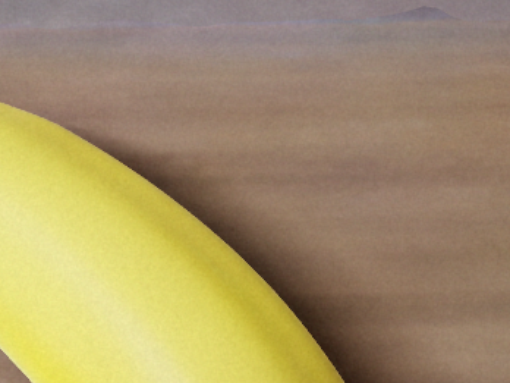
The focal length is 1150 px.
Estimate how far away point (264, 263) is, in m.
0.202
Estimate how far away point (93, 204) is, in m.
0.169
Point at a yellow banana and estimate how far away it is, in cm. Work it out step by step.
Position in the image: (98, 285)
Opposite edges: (13, 361), (184, 208)
Size in pixels = √((184 − 13)² + (361 − 208)²) = 229 px
Real size ≈ 3.4 cm
Distance from the camera = focal length × real size ÷ size in pixels = 1150 × 3.4 ÷ 229 = 17.1 cm
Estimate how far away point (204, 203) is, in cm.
20.8
